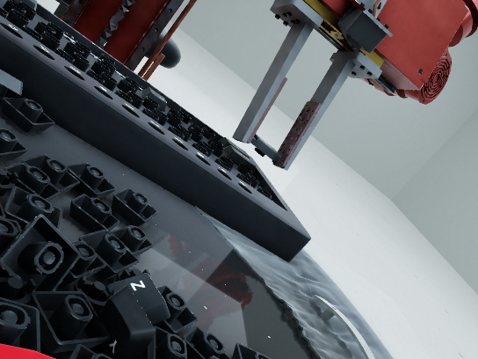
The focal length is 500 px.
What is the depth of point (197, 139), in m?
0.360
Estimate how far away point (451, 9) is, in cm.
38.3
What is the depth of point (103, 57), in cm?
35.5
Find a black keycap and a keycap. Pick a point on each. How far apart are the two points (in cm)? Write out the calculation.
Black keycap: at (271, 153), depth ≈ 37.5 cm
Keycap: at (53, 264), depth ≈ 13.9 cm
Offset in the image plane ≈ 9.0 cm
Depth offset = 37.5 - 13.9 = 23.6 cm
Total distance = √(offset in the image plane² + depth offset²) = √(9.0² + 23.6²) = 25.3 cm
